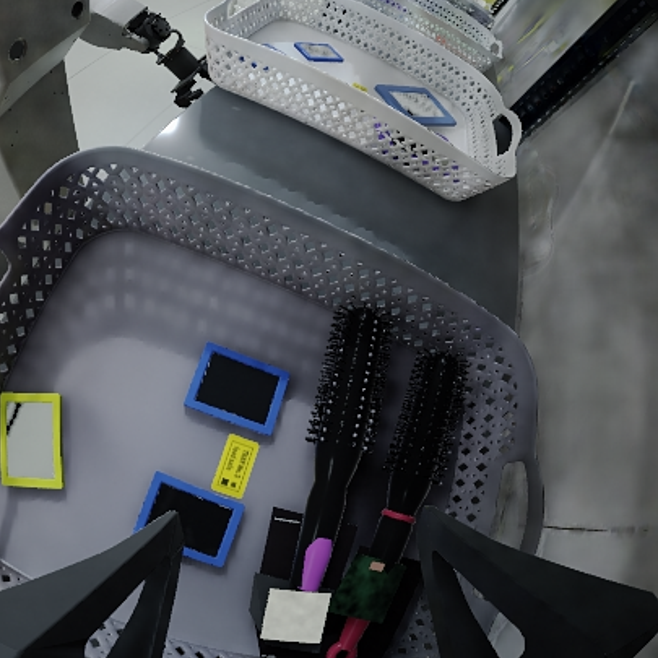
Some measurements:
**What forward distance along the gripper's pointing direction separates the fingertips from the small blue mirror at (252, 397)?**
Approximately 0.113 metres.

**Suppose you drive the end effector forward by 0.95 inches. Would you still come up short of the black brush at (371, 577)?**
Yes.

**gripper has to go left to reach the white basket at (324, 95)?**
No.

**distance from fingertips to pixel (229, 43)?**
Around 0.341 metres, I'd say.

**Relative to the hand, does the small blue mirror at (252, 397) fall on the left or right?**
The small blue mirror at (252, 397)? left.

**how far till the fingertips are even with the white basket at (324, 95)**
About 0.223 metres.

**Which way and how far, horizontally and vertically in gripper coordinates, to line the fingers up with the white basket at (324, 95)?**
Move 0.023 metres right and 0.218 metres up.

